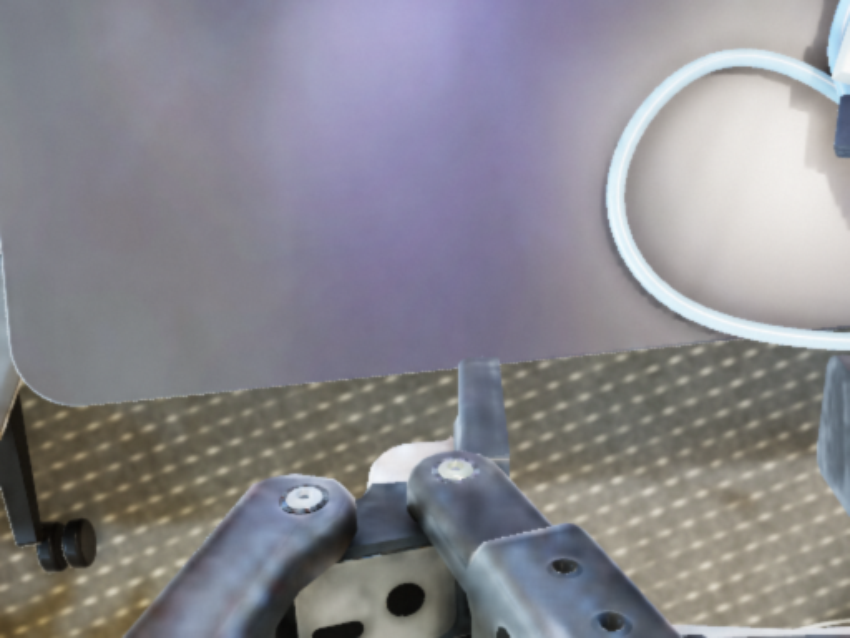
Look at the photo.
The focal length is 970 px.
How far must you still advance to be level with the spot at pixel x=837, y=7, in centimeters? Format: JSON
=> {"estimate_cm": 18.8}
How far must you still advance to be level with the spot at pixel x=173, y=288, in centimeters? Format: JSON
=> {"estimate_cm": 14.6}
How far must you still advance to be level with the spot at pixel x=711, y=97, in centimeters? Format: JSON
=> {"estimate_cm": 17.5}
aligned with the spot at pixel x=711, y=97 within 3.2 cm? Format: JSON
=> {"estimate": false}
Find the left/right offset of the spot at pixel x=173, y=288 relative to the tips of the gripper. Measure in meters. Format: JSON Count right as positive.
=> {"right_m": -0.129}
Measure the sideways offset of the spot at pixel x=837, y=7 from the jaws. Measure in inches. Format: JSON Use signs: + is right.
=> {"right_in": 3.5}
